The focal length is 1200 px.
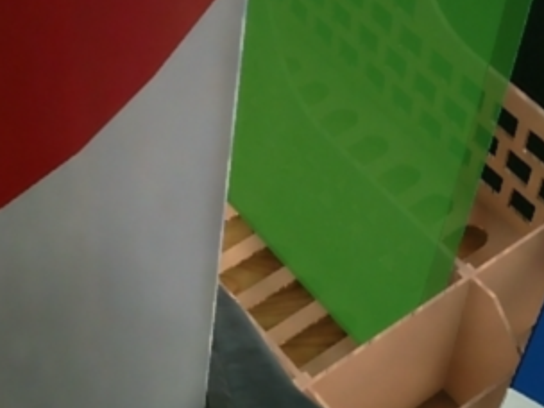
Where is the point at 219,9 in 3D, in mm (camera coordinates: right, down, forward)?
(-2, -8, 52)

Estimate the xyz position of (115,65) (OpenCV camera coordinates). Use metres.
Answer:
(-0.006, -0.005, 0.045)

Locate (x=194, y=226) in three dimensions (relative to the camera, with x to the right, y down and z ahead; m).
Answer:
(-0.004, 0.001, 0.066)

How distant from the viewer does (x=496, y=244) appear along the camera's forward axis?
578mm

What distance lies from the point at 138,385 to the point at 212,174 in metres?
0.02

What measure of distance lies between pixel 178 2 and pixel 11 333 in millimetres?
17

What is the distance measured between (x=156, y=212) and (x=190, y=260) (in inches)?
0.46

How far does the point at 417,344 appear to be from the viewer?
0.48m

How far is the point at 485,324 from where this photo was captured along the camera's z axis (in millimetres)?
480

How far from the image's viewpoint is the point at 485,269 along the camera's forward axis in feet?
1.56

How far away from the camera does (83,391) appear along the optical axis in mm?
65

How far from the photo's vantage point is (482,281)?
0.48m

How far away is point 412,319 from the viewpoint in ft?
1.51

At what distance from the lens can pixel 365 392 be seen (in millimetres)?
483

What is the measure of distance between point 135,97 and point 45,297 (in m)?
0.01

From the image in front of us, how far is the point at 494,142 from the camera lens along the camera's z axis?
0.58m
